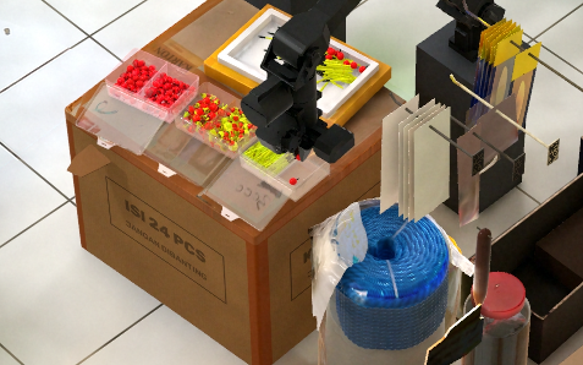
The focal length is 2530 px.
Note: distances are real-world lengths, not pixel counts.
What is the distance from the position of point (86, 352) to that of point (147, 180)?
0.350 metres

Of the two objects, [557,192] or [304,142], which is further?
[557,192]

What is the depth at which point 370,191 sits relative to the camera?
4.268m

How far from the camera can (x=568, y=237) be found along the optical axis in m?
4.430

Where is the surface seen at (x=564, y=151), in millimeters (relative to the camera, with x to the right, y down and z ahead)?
(502, -57, 4651)

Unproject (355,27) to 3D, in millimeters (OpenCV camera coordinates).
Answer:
(123, -299, 4884)

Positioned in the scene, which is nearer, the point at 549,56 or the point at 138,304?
the point at 138,304

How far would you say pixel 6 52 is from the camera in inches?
191.21

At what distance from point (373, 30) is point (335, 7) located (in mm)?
970

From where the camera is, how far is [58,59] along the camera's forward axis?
190.57 inches

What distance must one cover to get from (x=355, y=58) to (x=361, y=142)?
0.552ft

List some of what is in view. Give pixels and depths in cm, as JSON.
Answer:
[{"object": "clear bead box", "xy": [117, 107], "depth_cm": 423.2}]

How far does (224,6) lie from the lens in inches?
174.18

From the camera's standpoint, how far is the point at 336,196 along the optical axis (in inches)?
164.78

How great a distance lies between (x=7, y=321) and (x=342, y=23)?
878 mm

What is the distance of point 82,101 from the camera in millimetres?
4274

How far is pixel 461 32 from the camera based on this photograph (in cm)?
429.0

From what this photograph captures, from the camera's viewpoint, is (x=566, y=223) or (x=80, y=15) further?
(x=80, y=15)
